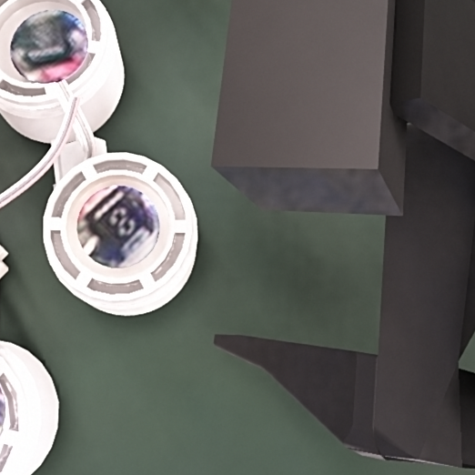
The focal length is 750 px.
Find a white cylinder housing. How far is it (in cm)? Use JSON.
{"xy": [142, 224], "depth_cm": 25.5}
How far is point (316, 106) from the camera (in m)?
0.10
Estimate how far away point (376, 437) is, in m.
0.15
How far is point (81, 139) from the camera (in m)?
0.27
